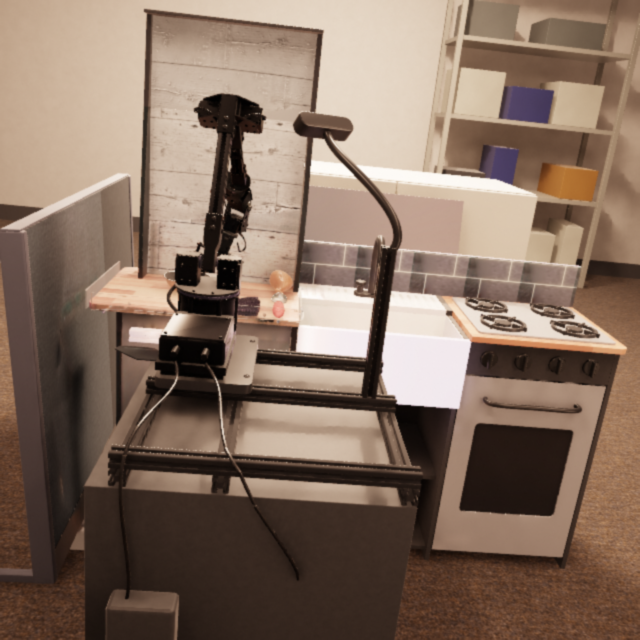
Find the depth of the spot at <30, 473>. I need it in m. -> 1.19
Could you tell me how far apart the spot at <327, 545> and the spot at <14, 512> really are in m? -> 0.97
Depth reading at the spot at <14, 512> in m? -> 1.46
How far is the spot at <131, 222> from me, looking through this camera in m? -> 1.88
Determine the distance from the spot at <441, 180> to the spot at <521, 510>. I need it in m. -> 1.19
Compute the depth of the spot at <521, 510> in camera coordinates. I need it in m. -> 1.42
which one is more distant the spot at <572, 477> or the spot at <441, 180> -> spot at <441, 180>
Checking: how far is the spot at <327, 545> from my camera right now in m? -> 0.78
